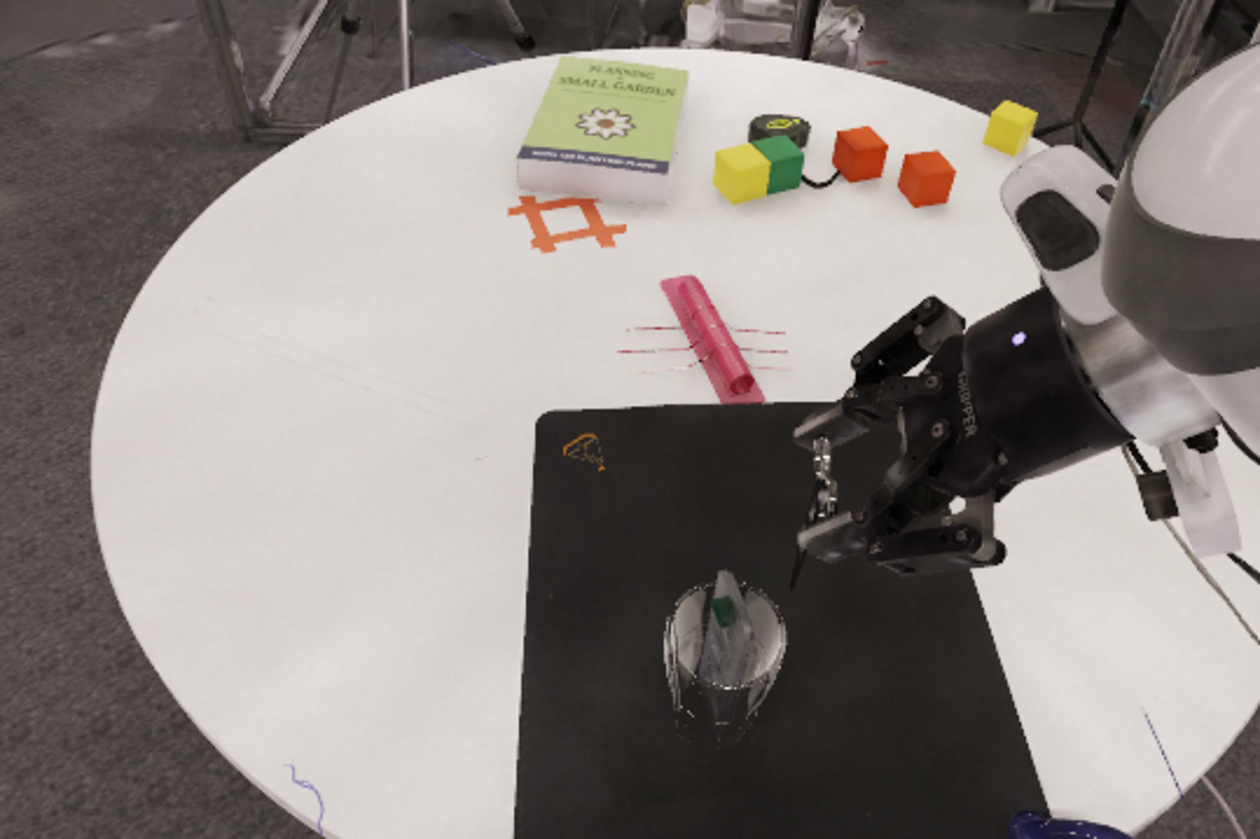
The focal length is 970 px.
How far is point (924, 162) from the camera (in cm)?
120.1
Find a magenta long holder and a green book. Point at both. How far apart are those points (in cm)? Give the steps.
Magenta long holder: at (718, 365), depth: about 94.9 cm
Green book: at (613, 157), depth: about 114.2 cm
Difference across the image: about 27.6 cm
Depth difference = 114.2 - 94.9 = 19.3 cm
Distance = sqrt(difference across the image^2 + depth difference^2) = sqrt(27.6^2 + 19.3^2) = 33.7 cm
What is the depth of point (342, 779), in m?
0.65
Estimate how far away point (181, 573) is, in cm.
74.7
